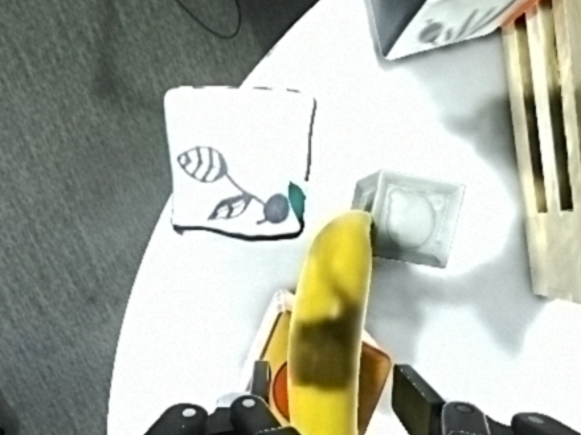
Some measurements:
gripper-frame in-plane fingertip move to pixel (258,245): 3.6 cm left; 5.3 cm up.
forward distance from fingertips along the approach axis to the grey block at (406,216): 6.8 cm.
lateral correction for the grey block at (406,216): Right.
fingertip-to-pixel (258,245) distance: 13.7 cm.
